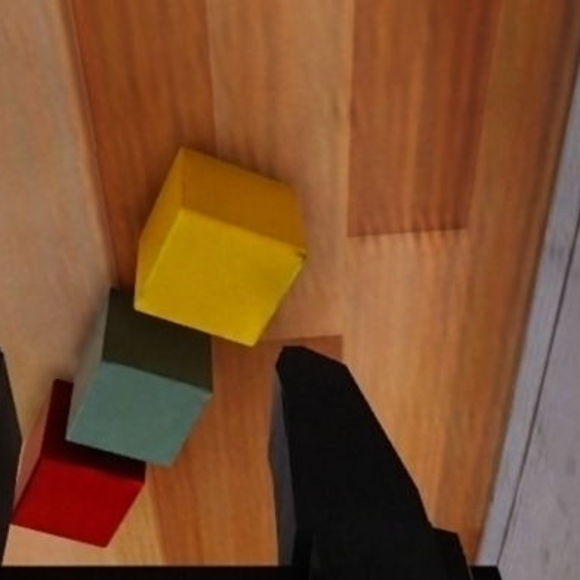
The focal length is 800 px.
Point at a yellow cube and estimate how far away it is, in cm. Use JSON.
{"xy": [206, 231], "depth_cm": 16.5}
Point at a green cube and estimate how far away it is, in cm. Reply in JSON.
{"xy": [122, 412], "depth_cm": 19.6}
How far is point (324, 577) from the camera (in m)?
0.098
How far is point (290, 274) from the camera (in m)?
0.171
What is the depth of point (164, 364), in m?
0.193
